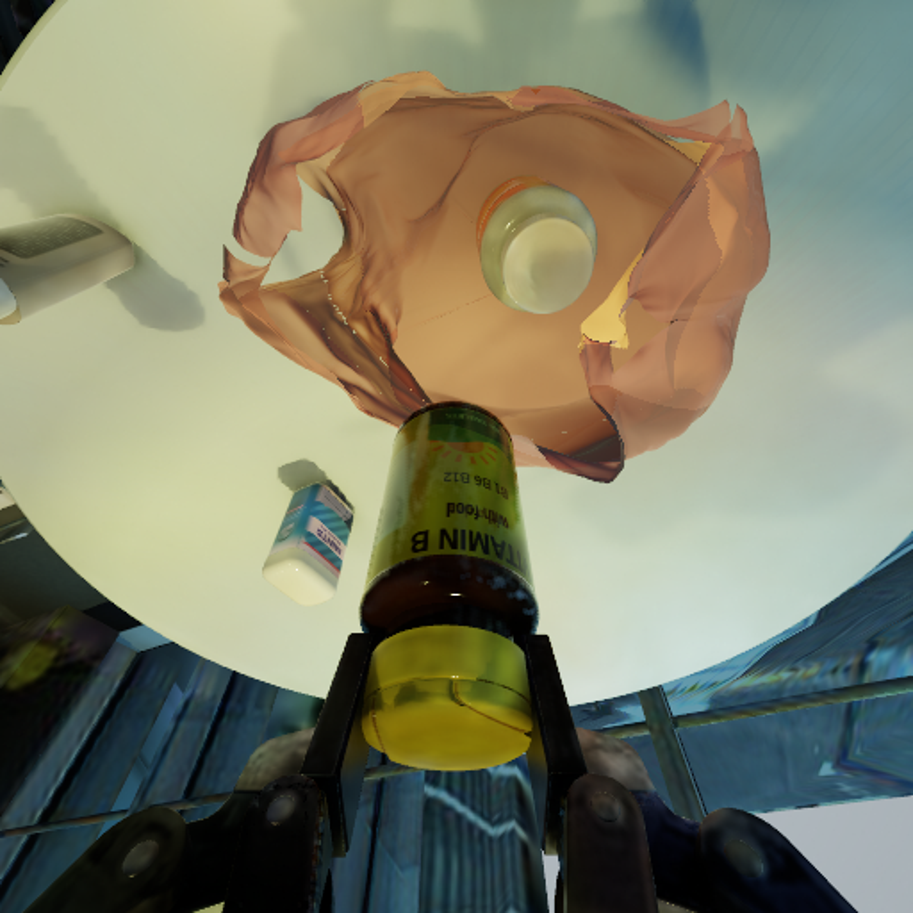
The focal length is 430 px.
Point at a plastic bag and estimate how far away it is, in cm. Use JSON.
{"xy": [423, 213], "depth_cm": 24.1}
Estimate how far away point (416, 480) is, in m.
0.130
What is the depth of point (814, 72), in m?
0.220
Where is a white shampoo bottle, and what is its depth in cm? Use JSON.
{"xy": [79, 248], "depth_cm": 23.3}
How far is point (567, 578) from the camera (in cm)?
49.3
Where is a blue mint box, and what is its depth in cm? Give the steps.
Pixel: (305, 537)
Edge pixels: (291, 598), (334, 494)
Apparent size = sqrt((334 - 291)**2 + (598 - 494)**2) = 113 px
True size ~ 9.5 cm
Depth = focal length * true size / apparent size = 430 * 9.5 / 113 = 36.2 cm
